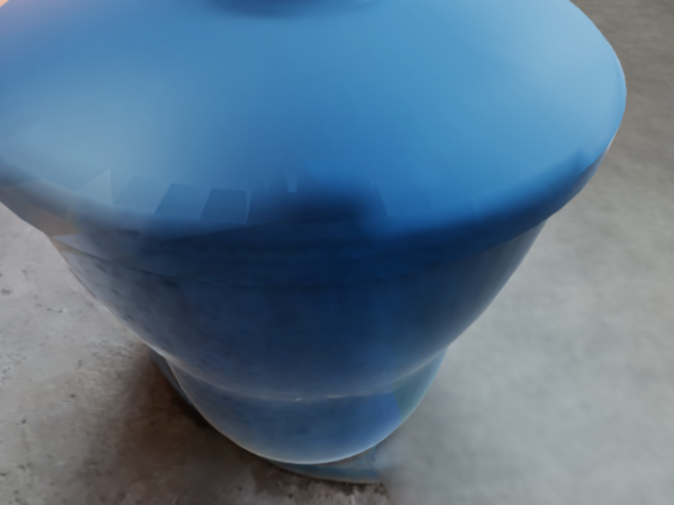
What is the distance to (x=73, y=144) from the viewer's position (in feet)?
1.429

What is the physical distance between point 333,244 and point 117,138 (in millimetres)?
208

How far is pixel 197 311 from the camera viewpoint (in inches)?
19.44

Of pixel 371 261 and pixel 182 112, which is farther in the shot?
pixel 182 112

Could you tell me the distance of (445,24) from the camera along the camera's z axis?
1.752 ft

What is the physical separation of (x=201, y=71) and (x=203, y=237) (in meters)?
0.175

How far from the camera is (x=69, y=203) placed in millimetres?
408

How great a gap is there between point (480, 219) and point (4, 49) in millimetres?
513

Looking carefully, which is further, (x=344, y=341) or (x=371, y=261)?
(x=344, y=341)

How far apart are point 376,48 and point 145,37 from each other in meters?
0.226

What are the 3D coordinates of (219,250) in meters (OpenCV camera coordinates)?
(-0.088, -0.002, 0.387)

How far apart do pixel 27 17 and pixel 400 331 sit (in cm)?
54.7

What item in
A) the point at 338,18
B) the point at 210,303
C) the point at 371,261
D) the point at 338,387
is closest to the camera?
the point at 371,261

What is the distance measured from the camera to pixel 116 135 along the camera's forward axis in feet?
1.432

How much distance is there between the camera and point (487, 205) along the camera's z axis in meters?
0.416

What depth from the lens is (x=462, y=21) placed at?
0.546 meters

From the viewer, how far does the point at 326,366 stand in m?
0.584

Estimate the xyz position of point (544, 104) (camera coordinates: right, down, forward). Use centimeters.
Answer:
(19.6, -13.9, 48.9)

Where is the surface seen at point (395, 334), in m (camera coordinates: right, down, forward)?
(0.062, 0.087, 0.549)

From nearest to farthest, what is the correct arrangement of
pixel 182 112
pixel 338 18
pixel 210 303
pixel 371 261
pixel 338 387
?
pixel 371 261 < pixel 182 112 < pixel 210 303 < pixel 338 18 < pixel 338 387

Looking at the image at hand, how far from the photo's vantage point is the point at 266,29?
19.53 inches

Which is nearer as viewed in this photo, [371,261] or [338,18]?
[371,261]

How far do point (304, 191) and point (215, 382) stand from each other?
1.278ft
